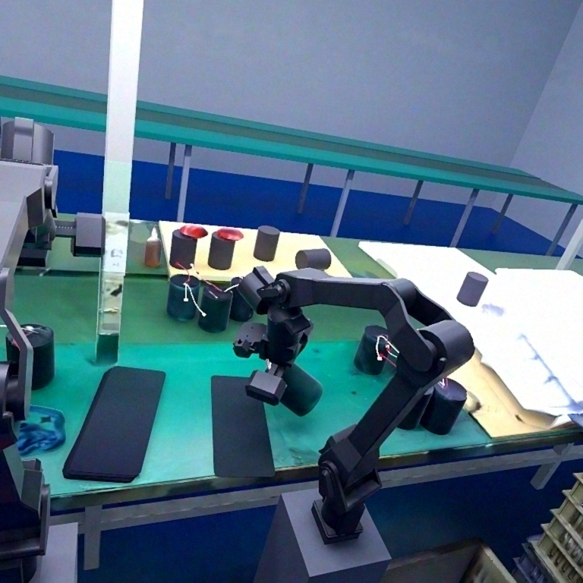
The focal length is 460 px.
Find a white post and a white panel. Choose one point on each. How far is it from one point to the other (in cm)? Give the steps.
White post: at (121, 80), depth ≈ 72.0 cm
White panel: at (506, 377), depth ≈ 116.9 cm
Difference across the image ≈ 97.6 cm
Depth difference = 116.9 − 72.0 = 44.9 cm
Total distance = √(difference across the image² + depth difference²) = √(97.6² + 44.9²) = 107.4 cm
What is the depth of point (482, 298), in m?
1.65
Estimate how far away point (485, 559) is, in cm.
115.0
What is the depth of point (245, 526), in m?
1.52
